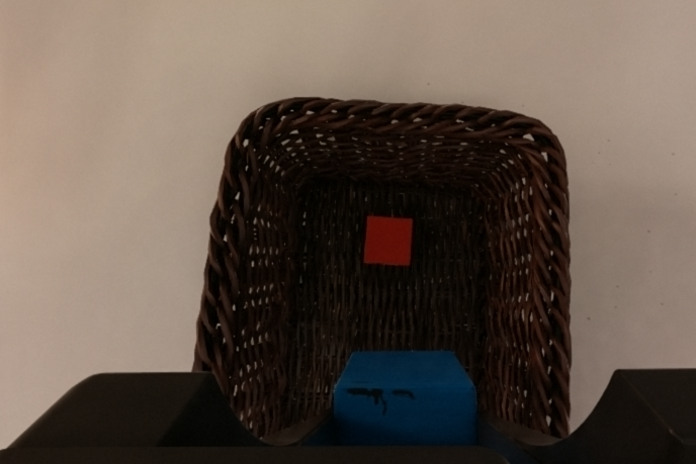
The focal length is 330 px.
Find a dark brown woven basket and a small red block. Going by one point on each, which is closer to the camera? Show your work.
Dark brown woven basket: at (385, 283), depth ≈ 22.8 cm
Small red block: at (395, 239), depth ≈ 20.5 cm
Compare the depths: 20.5 < 22.8
Answer: small red block
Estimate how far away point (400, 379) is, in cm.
12.3
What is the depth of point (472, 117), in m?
0.195
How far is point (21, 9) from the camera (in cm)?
28.6
